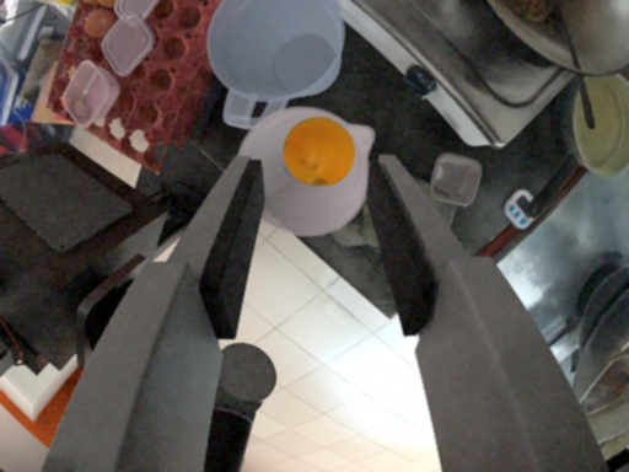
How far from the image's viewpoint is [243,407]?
1.079 ft

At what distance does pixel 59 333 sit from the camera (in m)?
0.298

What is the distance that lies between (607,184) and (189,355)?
2.518ft

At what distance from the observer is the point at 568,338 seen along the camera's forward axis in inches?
21.27

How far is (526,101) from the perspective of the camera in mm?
327

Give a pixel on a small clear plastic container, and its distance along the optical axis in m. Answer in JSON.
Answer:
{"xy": [84, 86], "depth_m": 0.330}

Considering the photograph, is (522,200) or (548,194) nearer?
(548,194)

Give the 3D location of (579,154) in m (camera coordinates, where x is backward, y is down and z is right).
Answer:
(-0.375, -0.136, 0.440)

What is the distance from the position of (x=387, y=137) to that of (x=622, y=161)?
1.556 feet

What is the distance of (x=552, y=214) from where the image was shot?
0.494 m

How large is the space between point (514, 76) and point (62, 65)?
704 millimetres

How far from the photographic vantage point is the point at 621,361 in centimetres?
36.7

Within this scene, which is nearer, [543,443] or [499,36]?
[543,443]

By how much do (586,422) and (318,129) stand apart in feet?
1.491

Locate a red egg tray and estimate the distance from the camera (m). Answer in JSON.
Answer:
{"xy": [170, 30], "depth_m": 0.314}

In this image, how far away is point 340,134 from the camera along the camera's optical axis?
1.433 ft

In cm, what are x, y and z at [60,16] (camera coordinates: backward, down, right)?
(-41.9, -50.6, -58.5)

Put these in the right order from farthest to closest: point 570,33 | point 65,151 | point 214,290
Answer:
1. point 65,151
2. point 570,33
3. point 214,290

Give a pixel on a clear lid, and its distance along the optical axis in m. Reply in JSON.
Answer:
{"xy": [119, 38], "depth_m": 0.309}

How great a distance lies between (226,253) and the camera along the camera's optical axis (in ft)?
0.148
